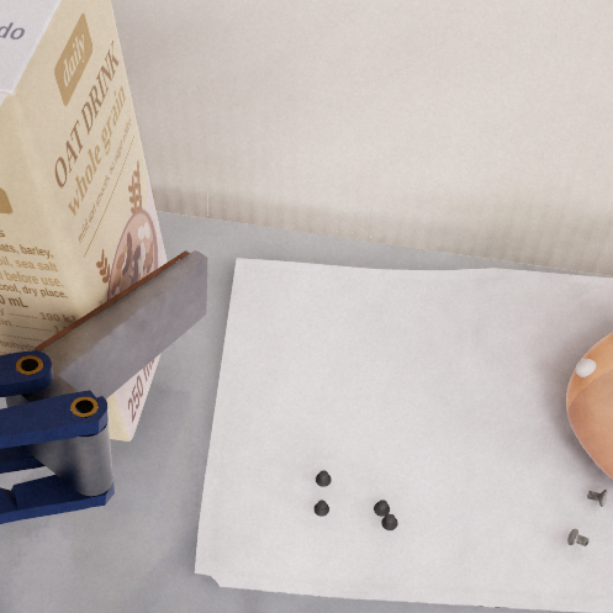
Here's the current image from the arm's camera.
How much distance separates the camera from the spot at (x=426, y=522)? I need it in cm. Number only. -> 30.7
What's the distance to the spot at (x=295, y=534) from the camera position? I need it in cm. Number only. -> 30.3
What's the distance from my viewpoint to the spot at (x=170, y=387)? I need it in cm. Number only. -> 34.1
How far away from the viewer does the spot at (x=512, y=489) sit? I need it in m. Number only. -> 0.314
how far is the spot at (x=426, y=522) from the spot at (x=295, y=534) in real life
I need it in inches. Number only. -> 1.6
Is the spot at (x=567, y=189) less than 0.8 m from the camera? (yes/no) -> yes
